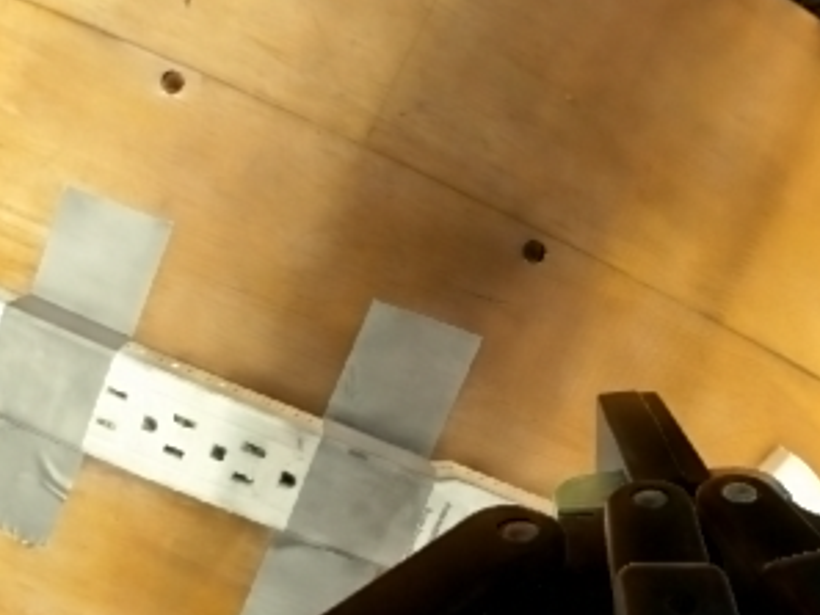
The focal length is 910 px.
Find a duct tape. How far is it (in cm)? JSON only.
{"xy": [20, 484], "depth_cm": 35.4}
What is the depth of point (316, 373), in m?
0.362
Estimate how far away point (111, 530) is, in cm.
36.4
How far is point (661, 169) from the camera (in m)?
0.364
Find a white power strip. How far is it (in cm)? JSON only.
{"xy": [169, 409], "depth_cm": 32.9}
